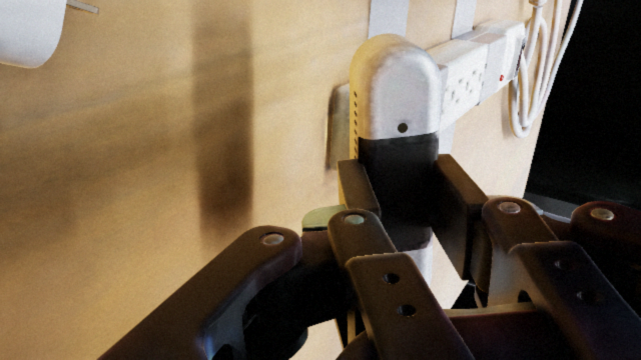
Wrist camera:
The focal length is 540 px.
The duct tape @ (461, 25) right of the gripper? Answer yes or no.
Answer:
Yes.
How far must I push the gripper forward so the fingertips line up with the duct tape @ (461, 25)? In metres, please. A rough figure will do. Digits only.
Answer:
0.24
